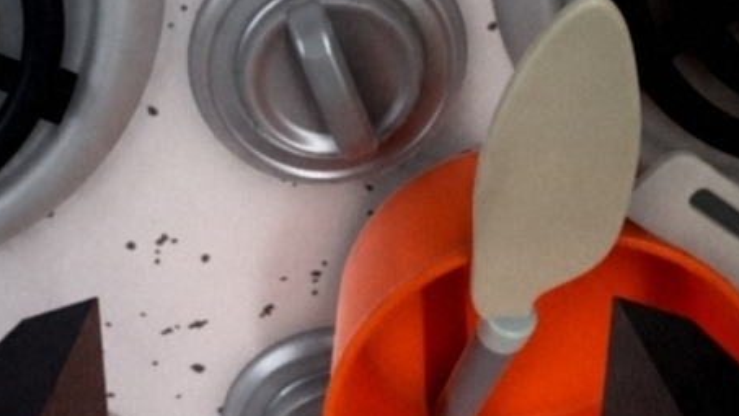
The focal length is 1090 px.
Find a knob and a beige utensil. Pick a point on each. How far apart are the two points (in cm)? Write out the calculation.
Knob: pixel (358, 7), depth ≈ 20.4 cm
Beige utensil: pixel (586, 160), depth ≈ 15.7 cm
Difference in the image plane ≈ 4.2 cm
Depth difference = 20.4 - 15.7 = 4.7 cm
Straight-line distance = √(difference in the image plane² + depth difference²) = √(4.2² + 4.7²) = 6.3 cm
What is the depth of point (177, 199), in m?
0.23
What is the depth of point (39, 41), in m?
0.20
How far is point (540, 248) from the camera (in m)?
0.18
